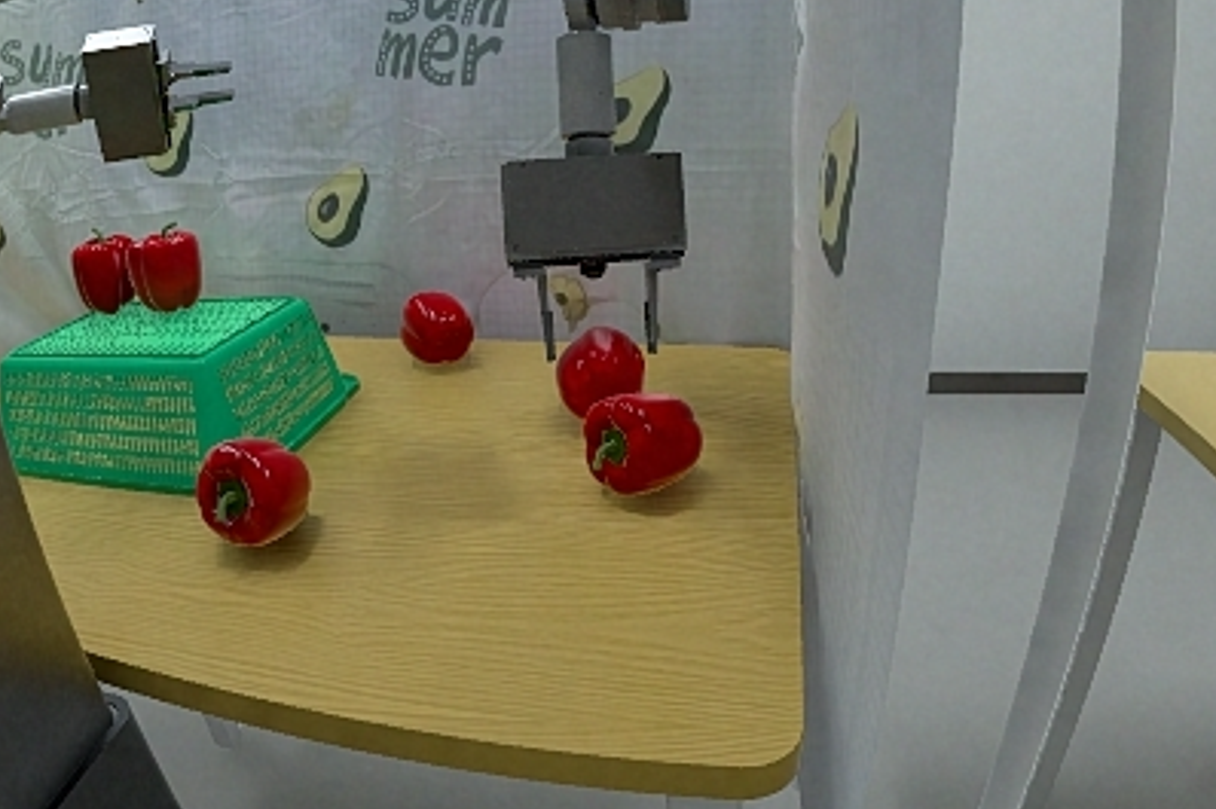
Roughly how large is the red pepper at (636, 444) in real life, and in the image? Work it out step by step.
Real size ≈ 8.3 cm
Edge pixels: (586, 444), (701, 444)
Apparent size = 701 - 586 = 115 px
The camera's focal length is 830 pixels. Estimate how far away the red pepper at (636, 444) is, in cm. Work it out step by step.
Distance from the camera = focal length * real size / apparent size = 830 * 8.3 / 115 = 59.9 cm
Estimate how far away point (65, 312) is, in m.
0.93
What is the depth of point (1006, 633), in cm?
152.8
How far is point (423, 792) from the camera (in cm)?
116.9
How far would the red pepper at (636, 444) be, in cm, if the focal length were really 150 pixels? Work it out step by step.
Distance from the camera = focal length * real size / apparent size = 150 * 8.3 / 115 = 10.8 cm
